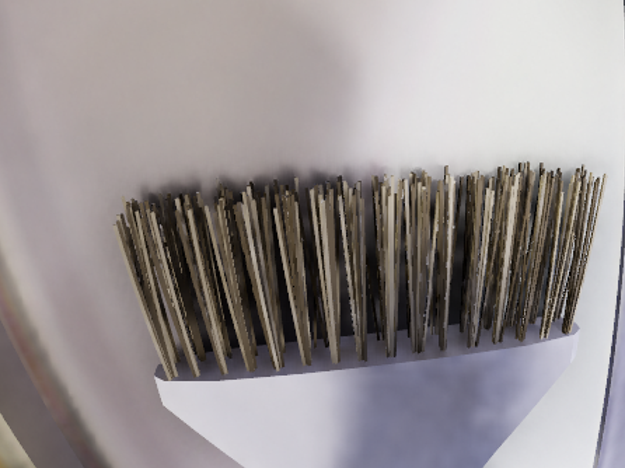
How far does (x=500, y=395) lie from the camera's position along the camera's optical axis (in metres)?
0.084

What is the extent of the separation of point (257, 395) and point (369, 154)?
0.042 meters

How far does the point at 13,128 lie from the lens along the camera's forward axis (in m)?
0.075

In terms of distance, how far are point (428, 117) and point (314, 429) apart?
0.176ft

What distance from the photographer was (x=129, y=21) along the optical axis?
71mm

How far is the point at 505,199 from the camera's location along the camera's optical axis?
74 millimetres

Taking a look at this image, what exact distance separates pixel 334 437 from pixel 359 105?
54 millimetres

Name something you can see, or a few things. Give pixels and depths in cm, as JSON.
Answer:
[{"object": "brush", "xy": [393, 463], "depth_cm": 8.7}]

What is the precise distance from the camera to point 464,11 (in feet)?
0.235

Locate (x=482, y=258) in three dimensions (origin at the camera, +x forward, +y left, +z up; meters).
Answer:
(0.077, -0.026, -0.004)

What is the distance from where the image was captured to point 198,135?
77mm

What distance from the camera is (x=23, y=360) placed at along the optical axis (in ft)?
0.297

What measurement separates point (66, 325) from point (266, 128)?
0.050 m

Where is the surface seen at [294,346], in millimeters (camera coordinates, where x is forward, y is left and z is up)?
(88, 3, -19)

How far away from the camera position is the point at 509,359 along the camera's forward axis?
81mm
